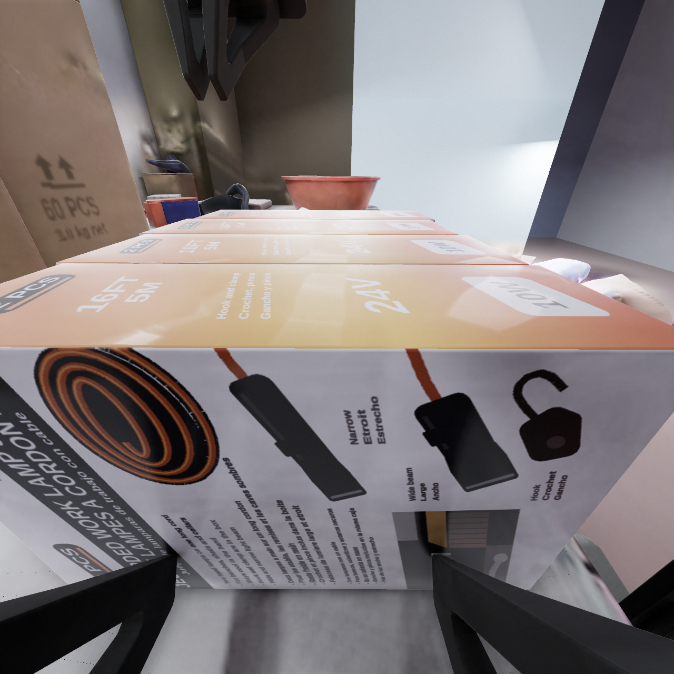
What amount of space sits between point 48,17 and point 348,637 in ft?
2.16

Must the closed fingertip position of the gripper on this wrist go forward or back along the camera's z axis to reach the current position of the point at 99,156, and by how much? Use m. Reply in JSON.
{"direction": "forward", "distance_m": 0.335}

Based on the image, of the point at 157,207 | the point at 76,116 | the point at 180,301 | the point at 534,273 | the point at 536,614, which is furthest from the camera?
the point at 157,207

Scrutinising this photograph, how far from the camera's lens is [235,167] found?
1.59 meters

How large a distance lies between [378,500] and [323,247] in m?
0.09

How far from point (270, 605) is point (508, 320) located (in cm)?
12.0

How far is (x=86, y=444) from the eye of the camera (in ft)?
0.21

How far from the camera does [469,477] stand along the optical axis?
2.72 inches

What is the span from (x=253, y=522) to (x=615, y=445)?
0.299 ft

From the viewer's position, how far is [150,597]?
0.252 ft

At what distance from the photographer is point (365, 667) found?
0.284 feet

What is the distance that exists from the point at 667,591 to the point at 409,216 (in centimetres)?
45.5

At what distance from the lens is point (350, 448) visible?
6.4 centimetres

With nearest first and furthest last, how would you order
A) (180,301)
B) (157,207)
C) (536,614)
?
(536,614)
(180,301)
(157,207)

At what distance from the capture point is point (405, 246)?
121mm

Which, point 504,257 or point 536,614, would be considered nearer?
point 536,614

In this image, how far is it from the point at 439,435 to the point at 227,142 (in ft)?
6.09

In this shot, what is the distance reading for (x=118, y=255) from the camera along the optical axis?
107mm

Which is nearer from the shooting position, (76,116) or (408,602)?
(408,602)

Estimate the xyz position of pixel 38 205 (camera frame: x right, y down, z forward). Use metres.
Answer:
(-0.364, -0.161, 0.346)

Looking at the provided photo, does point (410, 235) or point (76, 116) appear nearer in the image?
point (410, 235)

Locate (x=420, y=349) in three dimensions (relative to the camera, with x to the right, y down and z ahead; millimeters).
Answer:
(15, 2, 51)

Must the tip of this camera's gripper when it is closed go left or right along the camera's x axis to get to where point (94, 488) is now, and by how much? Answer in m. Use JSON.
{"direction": "left", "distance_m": 0.051}

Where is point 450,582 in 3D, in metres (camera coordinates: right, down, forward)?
(0.030, 0.065, 0.075)

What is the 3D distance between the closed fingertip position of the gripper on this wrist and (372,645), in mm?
32

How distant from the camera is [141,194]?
44.55 inches

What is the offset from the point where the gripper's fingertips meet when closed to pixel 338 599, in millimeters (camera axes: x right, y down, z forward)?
(11, 17, 11)
